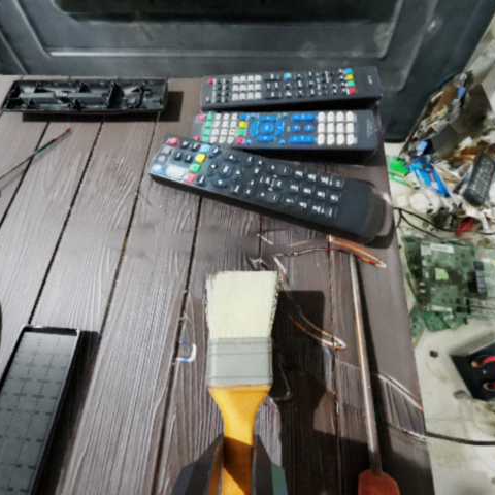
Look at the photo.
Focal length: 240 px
Counting only the direction the gripper points, the black remote at [246, 172] is ahead of the jaw tips by 53 millimetres.
The in-plane displacement between the gripper axis and the black remote at [246, 172] amounts to 0 millimetres to the right and 172 millimetres up.
